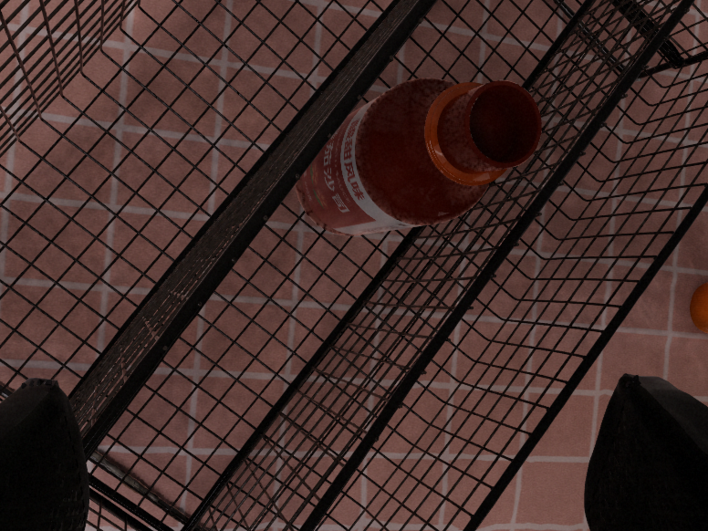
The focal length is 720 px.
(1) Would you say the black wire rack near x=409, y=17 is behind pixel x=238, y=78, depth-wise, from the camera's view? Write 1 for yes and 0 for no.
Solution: 0
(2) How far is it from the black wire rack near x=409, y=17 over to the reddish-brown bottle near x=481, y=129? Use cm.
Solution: 5.0 cm
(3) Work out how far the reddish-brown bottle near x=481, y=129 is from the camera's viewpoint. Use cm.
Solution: 21.7 cm
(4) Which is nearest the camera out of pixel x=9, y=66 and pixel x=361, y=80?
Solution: pixel x=361, y=80
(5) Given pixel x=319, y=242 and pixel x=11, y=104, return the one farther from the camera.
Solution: pixel x=319, y=242
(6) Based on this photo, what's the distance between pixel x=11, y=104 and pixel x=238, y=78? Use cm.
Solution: 14.0 cm
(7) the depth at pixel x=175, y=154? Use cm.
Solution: 35.1 cm
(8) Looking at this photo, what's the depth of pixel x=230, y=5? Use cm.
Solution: 36.0 cm
